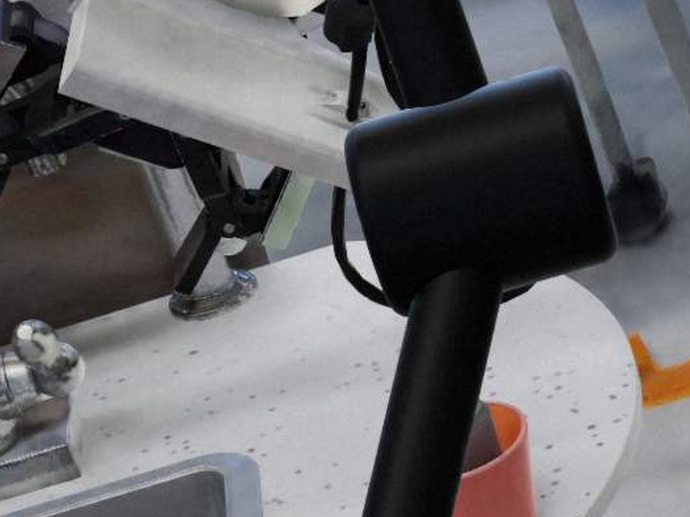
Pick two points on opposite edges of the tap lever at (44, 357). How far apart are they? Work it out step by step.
Physical span ≈ 3.3 cm
Edges: (6, 373), (74, 346)
Span in pixels = √((74 − 6)² + (373 − 346)²) = 73 px
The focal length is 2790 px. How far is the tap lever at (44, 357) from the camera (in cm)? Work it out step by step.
Distance = focal length × physical span / span in pixels = 2790 × 3.3 / 73 = 126.1 cm
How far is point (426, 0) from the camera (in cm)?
51.6
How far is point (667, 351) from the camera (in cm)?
233.3
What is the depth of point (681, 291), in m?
2.415
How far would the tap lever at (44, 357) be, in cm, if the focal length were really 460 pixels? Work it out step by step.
Distance = focal length × physical span / span in pixels = 460 × 3.3 / 73 = 20.8 cm
